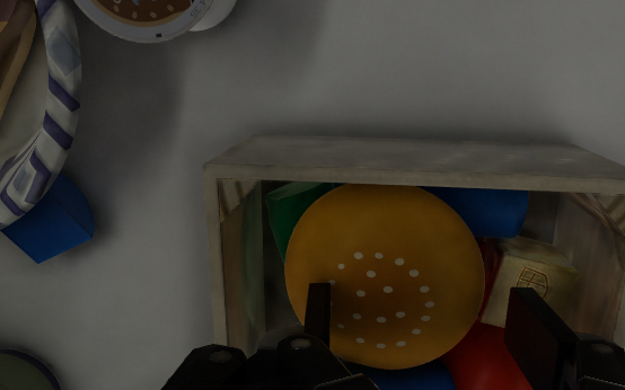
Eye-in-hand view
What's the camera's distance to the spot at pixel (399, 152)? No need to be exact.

17cm

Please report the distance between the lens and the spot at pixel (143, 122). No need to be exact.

21cm

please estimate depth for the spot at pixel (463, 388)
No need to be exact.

17cm

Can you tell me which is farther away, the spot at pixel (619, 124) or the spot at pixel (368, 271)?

The spot at pixel (619, 124)

